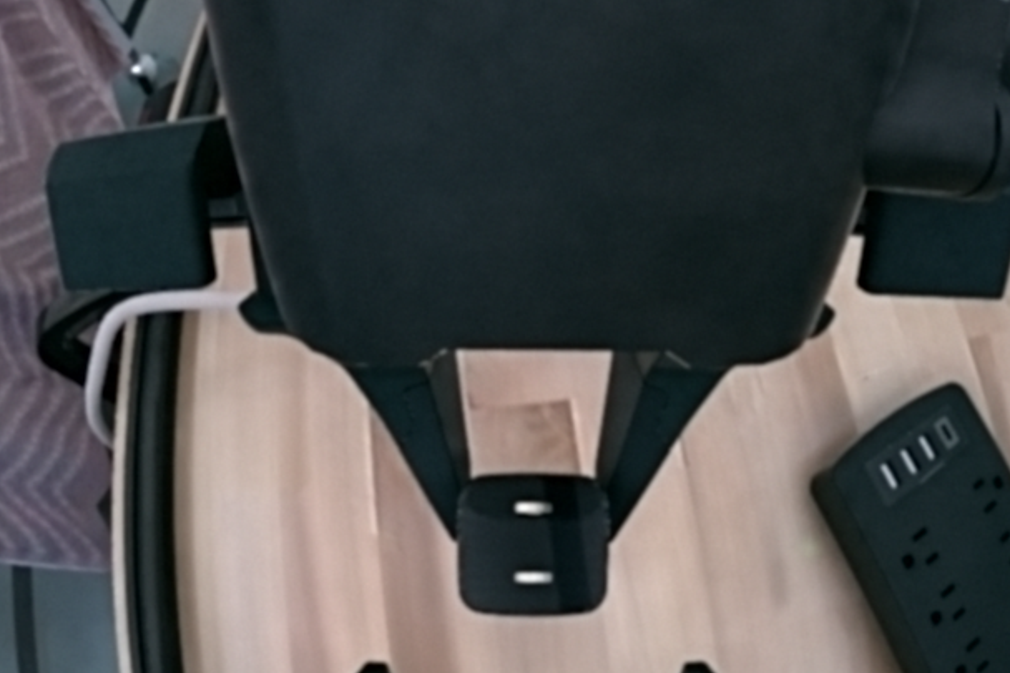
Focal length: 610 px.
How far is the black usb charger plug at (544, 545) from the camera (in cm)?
12.4
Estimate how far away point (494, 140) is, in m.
0.03
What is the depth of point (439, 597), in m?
0.24
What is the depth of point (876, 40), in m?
0.03
